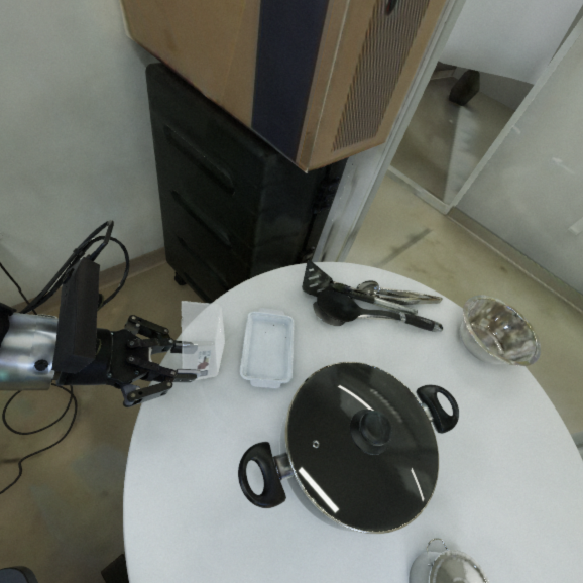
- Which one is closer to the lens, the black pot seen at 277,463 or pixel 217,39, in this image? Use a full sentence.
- Of the black pot seen at 277,463 and pixel 217,39, the lower depth value goes to the black pot seen at 277,463.
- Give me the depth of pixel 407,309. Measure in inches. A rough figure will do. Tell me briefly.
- The range from the camera to pixel 407,309 is 30 in.
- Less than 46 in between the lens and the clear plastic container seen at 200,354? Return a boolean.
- true
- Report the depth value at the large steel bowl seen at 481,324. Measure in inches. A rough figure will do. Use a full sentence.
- In camera coordinates, the large steel bowl seen at 481,324 has a depth of 31 in.
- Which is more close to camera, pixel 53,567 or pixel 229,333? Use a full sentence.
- Comparing pixel 53,567 and pixel 229,333, the smaller distance from the camera belongs to pixel 229,333.
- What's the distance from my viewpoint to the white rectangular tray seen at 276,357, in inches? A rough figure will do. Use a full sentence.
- Seen from the camera, the white rectangular tray seen at 276,357 lies at a depth of 24 in.
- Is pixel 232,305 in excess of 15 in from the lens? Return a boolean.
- true
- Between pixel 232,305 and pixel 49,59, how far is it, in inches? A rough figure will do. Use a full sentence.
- Measured point to point, pixel 49,59 and pixel 232,305 are 34 in apart.
